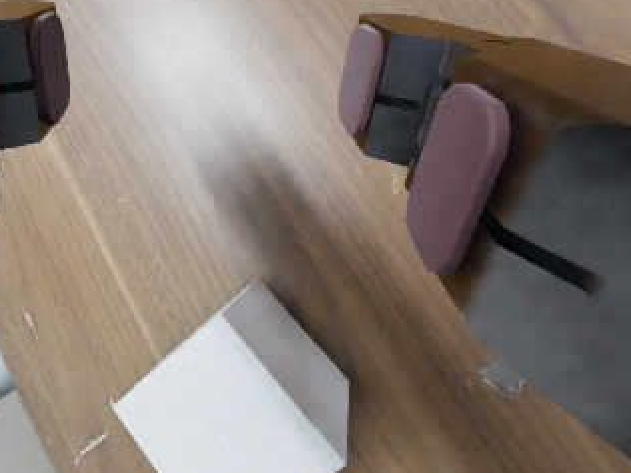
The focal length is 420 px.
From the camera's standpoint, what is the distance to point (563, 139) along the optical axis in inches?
2.26

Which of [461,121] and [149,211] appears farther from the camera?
[149,211]

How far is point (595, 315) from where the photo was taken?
2.42 inches

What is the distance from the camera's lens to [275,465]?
16.3 centimetres

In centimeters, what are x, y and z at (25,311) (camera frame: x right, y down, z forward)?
(-18.8, 5.1, 23.7)

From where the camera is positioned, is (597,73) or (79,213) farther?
(79,213)

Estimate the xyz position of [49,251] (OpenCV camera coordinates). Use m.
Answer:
(-0.168, 0.011, 0.231)

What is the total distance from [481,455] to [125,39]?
0.893 feet

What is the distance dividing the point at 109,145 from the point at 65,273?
3.36 inches

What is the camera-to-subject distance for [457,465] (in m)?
0.227

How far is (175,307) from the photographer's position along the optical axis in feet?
0.750

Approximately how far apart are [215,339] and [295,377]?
0.036m

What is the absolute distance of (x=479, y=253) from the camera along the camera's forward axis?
0.071 metres

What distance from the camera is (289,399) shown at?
0.522 feet

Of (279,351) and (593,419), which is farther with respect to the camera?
(279,351)

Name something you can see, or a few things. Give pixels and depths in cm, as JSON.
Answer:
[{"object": "white cube", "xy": [221, 447], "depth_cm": 16.4}]

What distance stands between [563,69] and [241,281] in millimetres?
174

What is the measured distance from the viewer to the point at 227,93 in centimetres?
21.2
